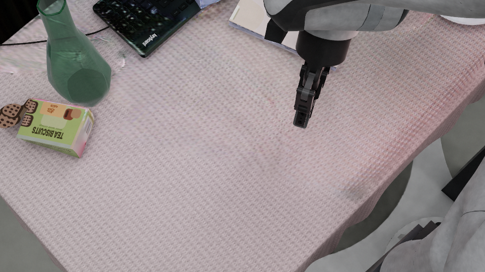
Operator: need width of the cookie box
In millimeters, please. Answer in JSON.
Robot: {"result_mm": 77}
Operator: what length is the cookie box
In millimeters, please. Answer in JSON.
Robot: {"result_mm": 151}
